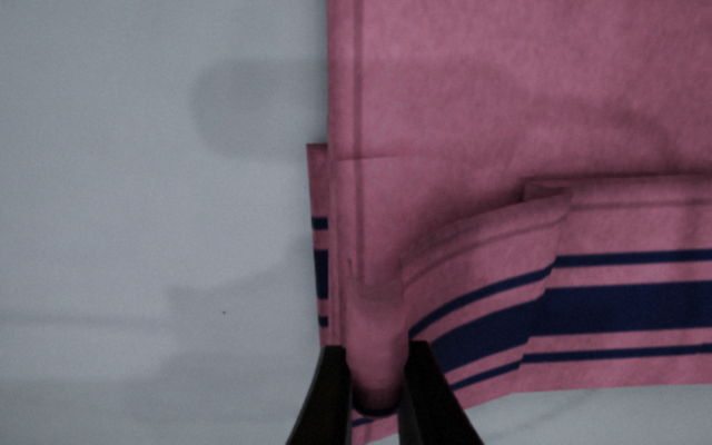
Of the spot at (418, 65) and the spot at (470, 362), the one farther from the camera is the spot at (470, 362).
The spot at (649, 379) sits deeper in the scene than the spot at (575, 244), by 2.8 cm.
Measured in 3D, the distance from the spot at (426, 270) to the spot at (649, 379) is 11.3 cm.
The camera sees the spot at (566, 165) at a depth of 14.2 cm.
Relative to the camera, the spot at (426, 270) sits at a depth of 11.8 cm.
